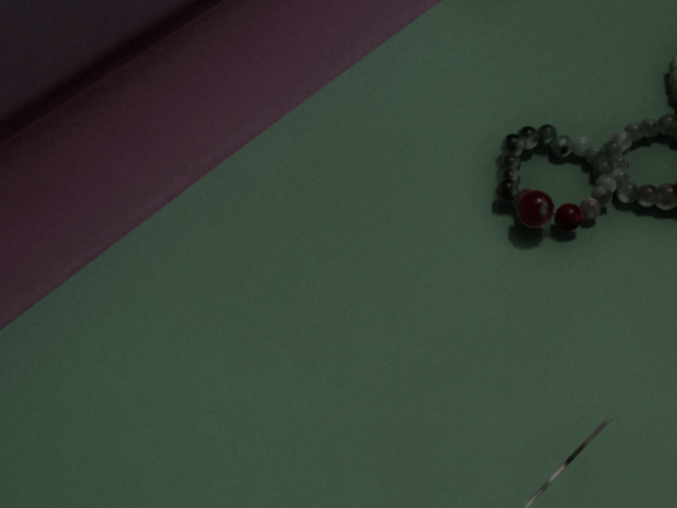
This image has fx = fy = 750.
### Is the surface at column 659, row 170 more than 30 cm from where the picture was taken? Answer in JSON.
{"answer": false}

### Could you estimate how far the surface at column 338, row 316 is from the camera in centimetres? Answer in JSON.
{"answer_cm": 15.7}

### distance from camera to the surface at column 48, row 104 in centimetres? Answer in JSON.
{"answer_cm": 19.8}

### Compare the depth of the surface at column 138, row 467 and the surface at column 80, row 178. Which is farther? Answer in JSON.
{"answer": "surface at column 80, row 178"}

### From where this photo was taken, how far away is the surface at column 281, row 167 in centimetres? Answer in JSON.
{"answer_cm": 18.1}

